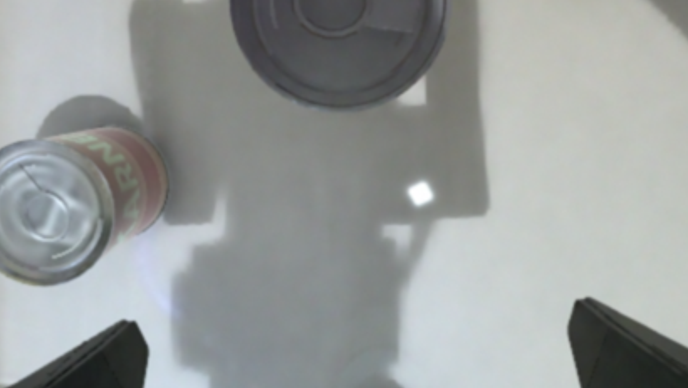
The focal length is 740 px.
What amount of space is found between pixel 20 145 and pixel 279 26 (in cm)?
13.1

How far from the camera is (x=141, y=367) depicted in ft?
0.492

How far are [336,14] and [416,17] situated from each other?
0.78 inches

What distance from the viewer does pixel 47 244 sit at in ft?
0.891

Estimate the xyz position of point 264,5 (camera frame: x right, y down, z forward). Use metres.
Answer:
(-0.020, -0.046, 0.179)

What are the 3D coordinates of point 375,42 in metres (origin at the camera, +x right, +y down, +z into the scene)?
(0.008, -0.037, 0.181)

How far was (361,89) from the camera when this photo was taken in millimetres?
181

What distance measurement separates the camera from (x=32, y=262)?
0.893 feet

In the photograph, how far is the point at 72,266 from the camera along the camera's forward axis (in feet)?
0.892

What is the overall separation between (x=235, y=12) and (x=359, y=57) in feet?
0.106

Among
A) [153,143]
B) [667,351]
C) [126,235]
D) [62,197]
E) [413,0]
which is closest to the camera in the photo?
[667,351]

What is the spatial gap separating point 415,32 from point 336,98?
2.5 cm

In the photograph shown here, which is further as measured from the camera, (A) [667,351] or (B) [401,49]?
(B) [401,49]

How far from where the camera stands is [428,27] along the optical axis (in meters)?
0.179

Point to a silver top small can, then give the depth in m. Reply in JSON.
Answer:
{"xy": [93, 195], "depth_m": 0.267}

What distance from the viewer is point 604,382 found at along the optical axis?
130mm

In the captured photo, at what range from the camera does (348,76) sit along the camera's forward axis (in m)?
0.181

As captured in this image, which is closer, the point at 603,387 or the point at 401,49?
the point at 603,387
